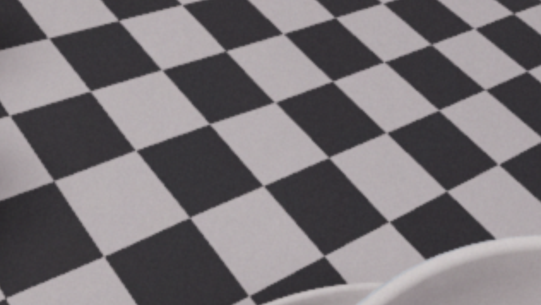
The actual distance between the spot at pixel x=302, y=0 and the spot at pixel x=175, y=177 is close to 0.17 m.
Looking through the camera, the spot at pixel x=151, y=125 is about 0.33 m away.
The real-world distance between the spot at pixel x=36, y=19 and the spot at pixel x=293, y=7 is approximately 0.14 m.
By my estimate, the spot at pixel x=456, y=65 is 0.40 m from the camera.
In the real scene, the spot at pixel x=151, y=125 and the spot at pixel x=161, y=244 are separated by 0.07 m, point to point.
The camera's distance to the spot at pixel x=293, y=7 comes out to 0.41 m.
